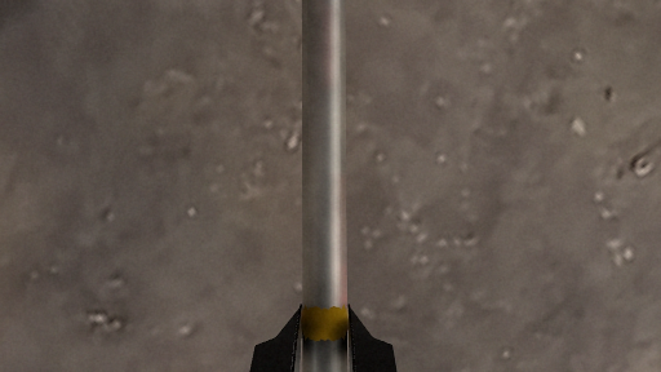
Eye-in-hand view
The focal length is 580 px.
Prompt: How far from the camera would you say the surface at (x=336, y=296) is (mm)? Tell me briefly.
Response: 182mm from the camera.

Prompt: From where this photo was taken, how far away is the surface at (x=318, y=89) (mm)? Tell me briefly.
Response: It's about 185mm away.

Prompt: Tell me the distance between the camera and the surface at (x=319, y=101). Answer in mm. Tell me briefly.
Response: That's 185mm.

